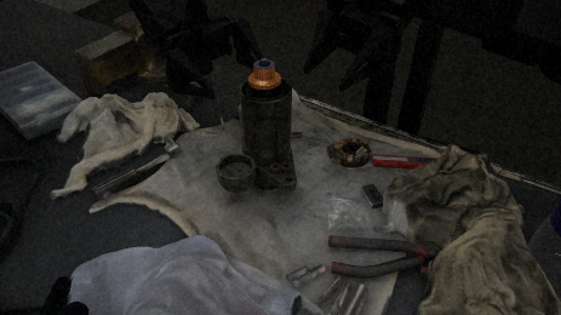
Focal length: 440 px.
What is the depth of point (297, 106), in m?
0.75
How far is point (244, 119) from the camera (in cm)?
53.4
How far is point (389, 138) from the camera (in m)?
0.67
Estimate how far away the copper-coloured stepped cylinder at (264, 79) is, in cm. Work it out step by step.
Real size ~ 4.9 cm
Endpoints: (264, 58), (264, 101)
Size in pixels = 101 - 58 = 43 px
Depth = focal length * real size / size in pixels = 440 * 4.9 / 43 = 50.1 cm
